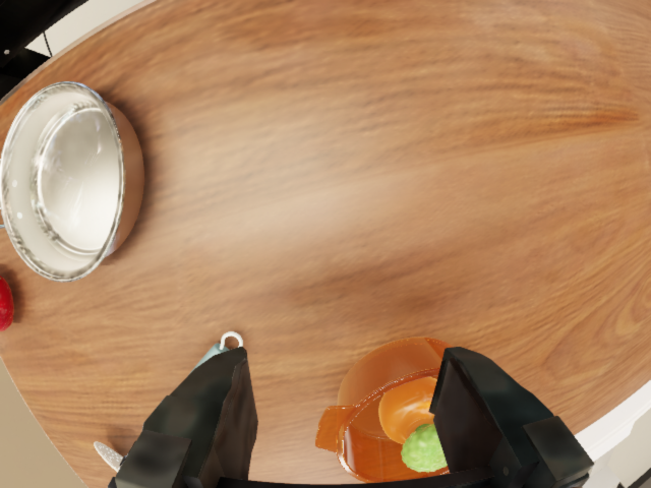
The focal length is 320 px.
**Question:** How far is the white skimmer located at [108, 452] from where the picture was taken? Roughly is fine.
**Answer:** 6 inches

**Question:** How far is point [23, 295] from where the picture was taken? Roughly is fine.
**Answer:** 6 inches

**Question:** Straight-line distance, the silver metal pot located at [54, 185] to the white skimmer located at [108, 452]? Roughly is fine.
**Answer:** 7 inches

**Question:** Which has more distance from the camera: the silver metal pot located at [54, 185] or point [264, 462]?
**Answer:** Point [264, 462]

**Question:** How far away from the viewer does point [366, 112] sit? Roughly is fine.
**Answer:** 5 inches

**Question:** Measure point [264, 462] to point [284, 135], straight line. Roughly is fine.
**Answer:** 8 inches

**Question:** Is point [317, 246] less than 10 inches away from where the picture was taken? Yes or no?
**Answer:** Yes

